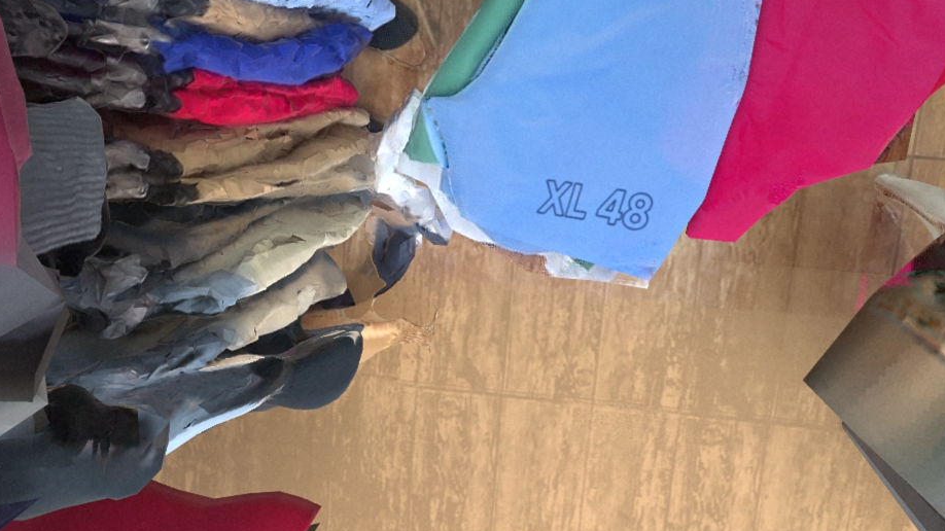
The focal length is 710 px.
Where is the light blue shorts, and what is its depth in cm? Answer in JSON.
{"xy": [566, 115], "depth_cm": 83.4}
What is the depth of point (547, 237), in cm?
85.9
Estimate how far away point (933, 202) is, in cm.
115.1
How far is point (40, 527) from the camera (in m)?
1.025
